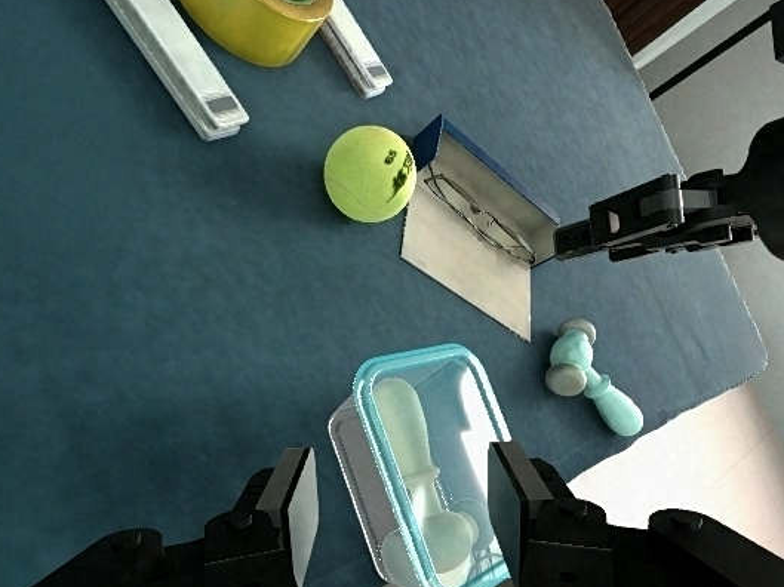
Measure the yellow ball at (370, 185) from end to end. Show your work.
Physical size ≈ 6.3 cm
Opposite edges: (370, 126), (370, 221)
Size in pixels = 221 − 126 = 95 px
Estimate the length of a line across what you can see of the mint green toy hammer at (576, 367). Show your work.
Physical size ≈ 10.5 cm
Opposite edges: (557, 332), (609, 426)
Size in pixels = √((609 − 557)² + (426 − 332)²) = 107 px
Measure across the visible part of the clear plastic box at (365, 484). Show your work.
Physical size ≈ 10.9 cm
Opposite edges: (339, 406), (400, 585)
Size in pixels = √((400 − 339)² + (585 − 406)²) = 189 px
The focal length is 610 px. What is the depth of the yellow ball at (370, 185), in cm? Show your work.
Distance = focal length × physical size ÷ size in pixels = 610 × 6.3 ÷ 95 = 40.5 cm
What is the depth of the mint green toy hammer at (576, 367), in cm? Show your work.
Distance = focal length × physical size ÷ size in pixels = 610 × 10.5 ÷ 107 = 59.9 cm
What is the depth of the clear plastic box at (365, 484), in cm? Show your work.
Distance = focal length × physical size ÷ size in pixels = 610 × 10.9 ÷ 189 = 35.2 cm
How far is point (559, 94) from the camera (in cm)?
81.4
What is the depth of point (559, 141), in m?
0.763
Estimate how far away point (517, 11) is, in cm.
81.6
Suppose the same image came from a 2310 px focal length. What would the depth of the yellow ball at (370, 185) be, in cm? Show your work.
Distance = focal length × physical size ÷ size in pixels = 2310 × 6.3 ÷ 95 = 153.2 cm
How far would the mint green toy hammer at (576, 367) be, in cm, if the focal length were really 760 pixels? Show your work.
Distance = focal length × physical size ÷ size in pixels = 760 × 10.5 ÷ 107 = 74.6 cm
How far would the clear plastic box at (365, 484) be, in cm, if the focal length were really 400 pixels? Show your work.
Distance = focal length × physical size ÷ size in pixels = 400 × 10.9 ÷ 189 = 23.1 cm
